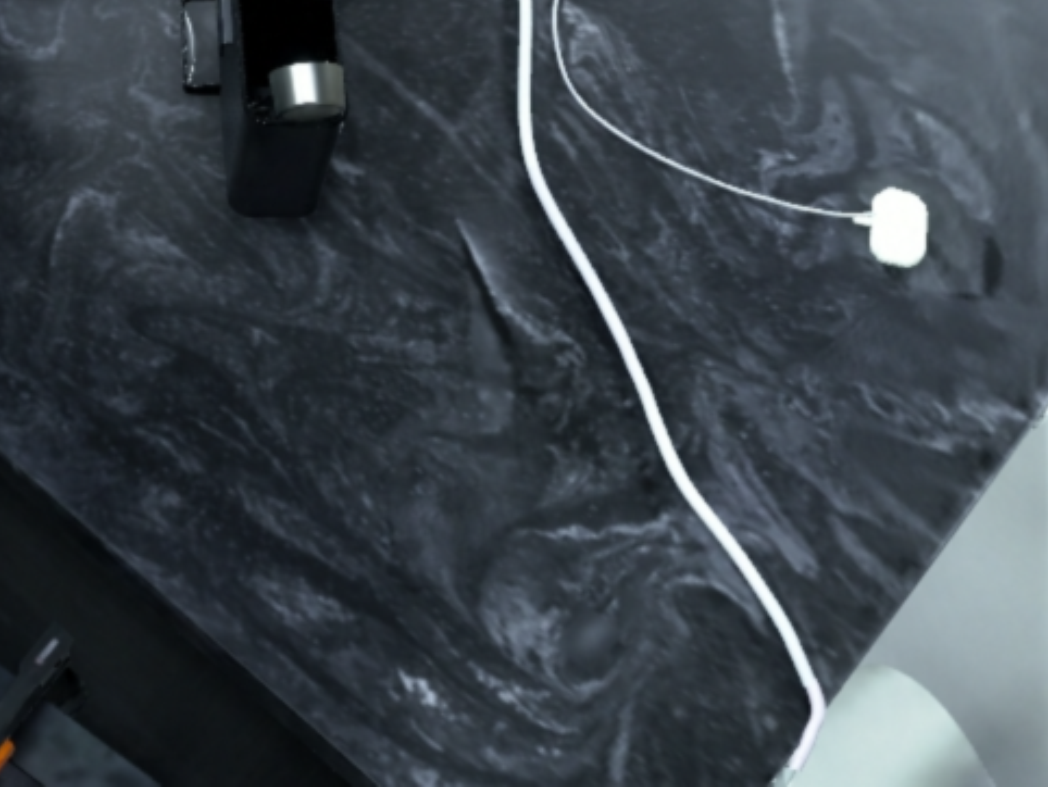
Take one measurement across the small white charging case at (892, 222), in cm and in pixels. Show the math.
Actual span ~ 5.5 cm
Edge pixels: (872, 200), (923, 256)
Span in pixels = sqrt((923 - 872)**2 + (256 - 200)**2) = 76 px
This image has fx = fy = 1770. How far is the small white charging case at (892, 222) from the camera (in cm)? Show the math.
Depth = focal length * actual span / span in pixels = 1770 * 5.5 / 76 = 128.1 cm
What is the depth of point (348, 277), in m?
1.120
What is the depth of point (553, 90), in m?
1.235
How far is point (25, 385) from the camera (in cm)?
102.5
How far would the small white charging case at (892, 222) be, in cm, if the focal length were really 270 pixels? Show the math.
Depth = focal length * actual span / span in pixels = 270 * 5.5 / 76 = 19.5 cm
